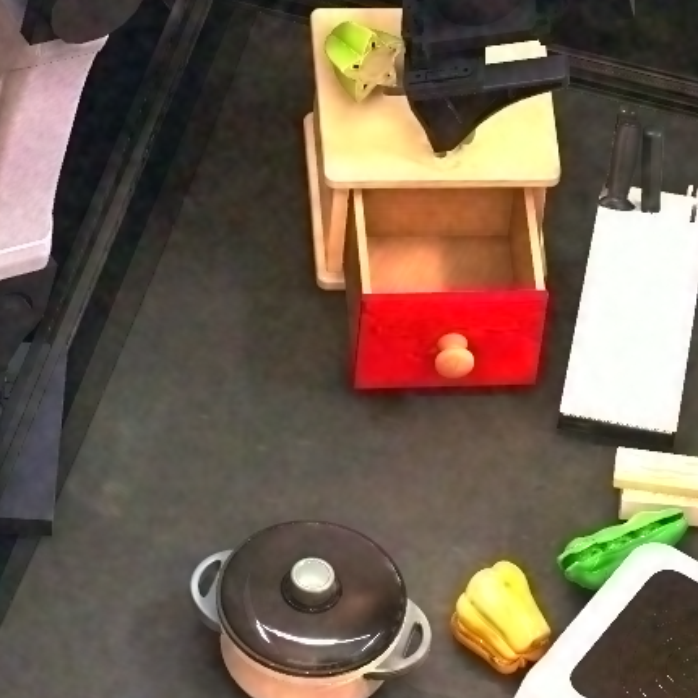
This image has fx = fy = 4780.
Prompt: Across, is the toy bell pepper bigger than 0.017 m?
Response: Yes

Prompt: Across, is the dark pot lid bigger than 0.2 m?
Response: No

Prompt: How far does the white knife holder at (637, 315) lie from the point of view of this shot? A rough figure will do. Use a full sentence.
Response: The estimated depth of the white knife holder at (637, 315) from the camera is 3.0 m.

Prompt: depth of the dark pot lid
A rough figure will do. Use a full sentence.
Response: The dark pot lid appears at a camera distance of 2.8 m.

